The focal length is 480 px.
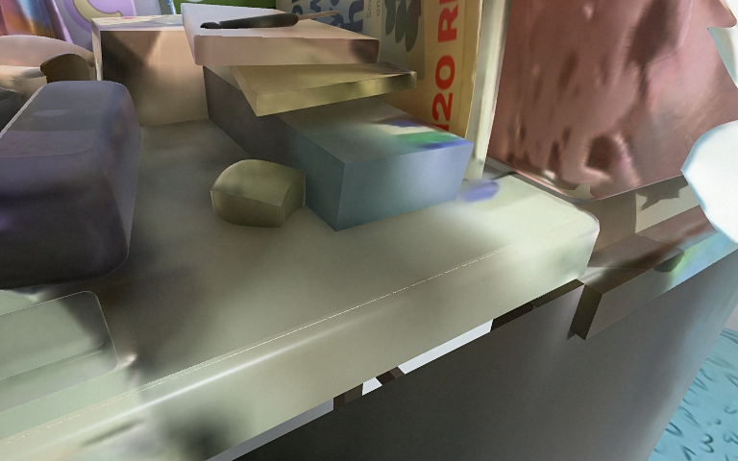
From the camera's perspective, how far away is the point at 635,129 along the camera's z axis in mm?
169

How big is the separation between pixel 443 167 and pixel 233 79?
11.4cm

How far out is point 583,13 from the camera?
158 mm

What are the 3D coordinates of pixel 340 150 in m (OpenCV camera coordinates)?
(-0.009, -0.026, 0.153)

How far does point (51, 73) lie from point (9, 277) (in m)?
0.146

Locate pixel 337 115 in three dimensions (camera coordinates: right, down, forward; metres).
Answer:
(-0.012, -0.045, 0.185)

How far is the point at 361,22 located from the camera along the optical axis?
24.6cm

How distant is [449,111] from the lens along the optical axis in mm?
194

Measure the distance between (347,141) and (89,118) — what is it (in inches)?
3.33

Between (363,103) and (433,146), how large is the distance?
53 millimetres

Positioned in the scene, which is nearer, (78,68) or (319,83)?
(319,83)

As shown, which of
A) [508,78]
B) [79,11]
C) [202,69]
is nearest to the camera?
[508,78]

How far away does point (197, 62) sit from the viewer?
0.135 metres

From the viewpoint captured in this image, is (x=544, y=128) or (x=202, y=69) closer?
(x=544, y=128)

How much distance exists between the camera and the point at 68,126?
0.486 ft

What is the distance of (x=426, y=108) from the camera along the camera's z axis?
8.18 inches

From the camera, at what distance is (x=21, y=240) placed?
0.388 ft
